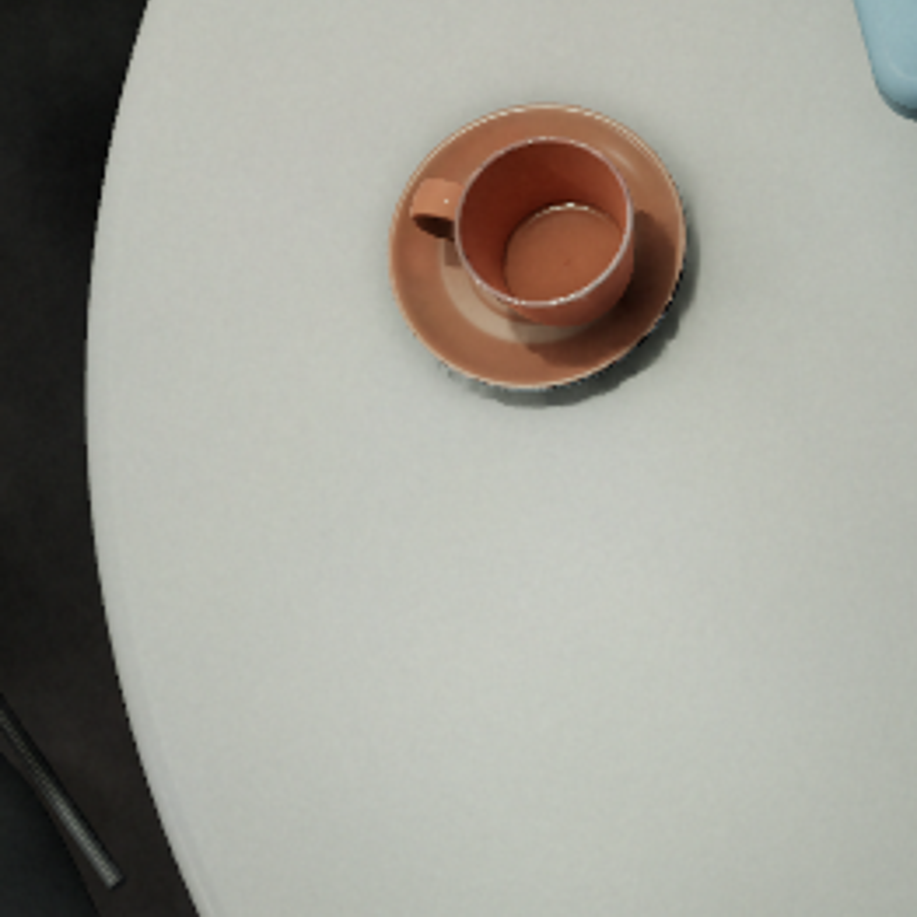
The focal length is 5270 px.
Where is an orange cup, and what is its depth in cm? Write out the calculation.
Location: (575, 260)
Edges: (483, 164), (622, 296)
Span in the image = sqrt((622 - 483)**2 + (296 - 164)**2) = 192 px
True span ~ 6.3 cm
Depth = focal length * true span / span in the image = 5270 * 6.3 / 192 = 172.9 cm
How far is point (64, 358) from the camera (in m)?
2.907
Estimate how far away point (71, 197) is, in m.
2.941
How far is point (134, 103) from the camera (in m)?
1.791
